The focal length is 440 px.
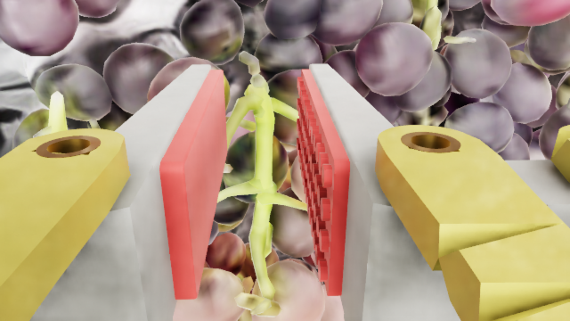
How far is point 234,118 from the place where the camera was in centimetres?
11.9

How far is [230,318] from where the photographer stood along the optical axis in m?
0.148

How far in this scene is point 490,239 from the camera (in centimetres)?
3.1

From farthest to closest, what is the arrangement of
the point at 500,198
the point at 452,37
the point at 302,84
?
1. the point at 452,37
2. the point at 302,84
3. the point at 500,198

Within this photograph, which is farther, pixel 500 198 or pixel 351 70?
pixel 351 70

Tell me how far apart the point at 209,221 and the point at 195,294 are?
17mm

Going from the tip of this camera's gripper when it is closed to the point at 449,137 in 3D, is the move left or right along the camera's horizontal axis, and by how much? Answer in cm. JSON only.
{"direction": "right", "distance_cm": 2.3}

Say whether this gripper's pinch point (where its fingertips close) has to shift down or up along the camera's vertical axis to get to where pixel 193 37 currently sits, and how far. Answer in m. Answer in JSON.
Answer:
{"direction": "up", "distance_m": 0.033}

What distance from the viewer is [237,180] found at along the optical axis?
0.475 ft

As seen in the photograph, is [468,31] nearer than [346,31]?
No

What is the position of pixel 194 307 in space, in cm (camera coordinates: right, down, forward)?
(-2.9, 4.7, 14.3)

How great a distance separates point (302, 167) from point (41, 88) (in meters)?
0.110

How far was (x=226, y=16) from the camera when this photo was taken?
0.537ft

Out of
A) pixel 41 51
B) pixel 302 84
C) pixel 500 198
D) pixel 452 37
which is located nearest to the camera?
pixel 500 198

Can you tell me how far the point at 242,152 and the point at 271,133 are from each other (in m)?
0.016

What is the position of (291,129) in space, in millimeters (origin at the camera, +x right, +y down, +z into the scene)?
(2, -10, 146)

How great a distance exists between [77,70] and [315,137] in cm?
12.0

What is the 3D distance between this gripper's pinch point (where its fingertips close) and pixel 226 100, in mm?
32

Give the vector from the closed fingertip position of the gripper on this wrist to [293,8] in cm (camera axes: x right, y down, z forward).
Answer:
(0.9, -3.8, 3.7)

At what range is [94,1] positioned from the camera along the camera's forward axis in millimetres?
161

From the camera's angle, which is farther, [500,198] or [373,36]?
[373,36]

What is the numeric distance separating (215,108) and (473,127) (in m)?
0.123

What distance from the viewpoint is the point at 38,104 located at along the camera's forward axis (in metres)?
0.179

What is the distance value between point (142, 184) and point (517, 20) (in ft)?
0.481

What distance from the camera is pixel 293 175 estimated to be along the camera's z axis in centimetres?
13.5

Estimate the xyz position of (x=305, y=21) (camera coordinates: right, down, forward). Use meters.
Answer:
(0.007, -0.046, 0.147)

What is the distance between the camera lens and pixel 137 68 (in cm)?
15.8
